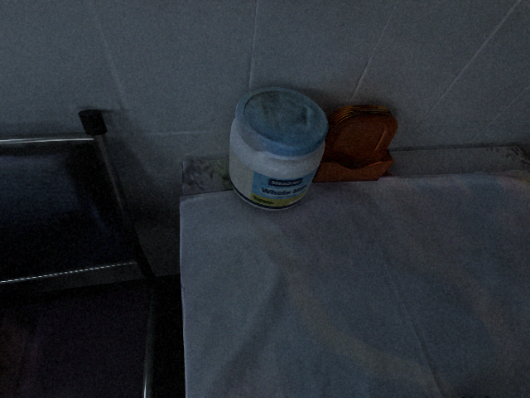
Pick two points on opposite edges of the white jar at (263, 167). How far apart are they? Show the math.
True size ≈ 14.8 cm
Edge pixels: (229, 159), (312, 179)
Apparent size = √((312 − 229)² + (179 − 159)²) = 85 px
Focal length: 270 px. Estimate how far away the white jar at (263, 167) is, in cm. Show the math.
Depth = focal length × true size / apparent size = 270 × 14.8 / 85 = 47.0 cm
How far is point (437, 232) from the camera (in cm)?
55.0
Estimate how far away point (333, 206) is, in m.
0.55
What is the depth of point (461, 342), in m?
0.44
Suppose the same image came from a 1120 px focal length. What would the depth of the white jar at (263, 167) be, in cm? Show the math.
Depth = focal length × true size / apparent size = 1120 × 14.8 / 85 = 195.0 cm
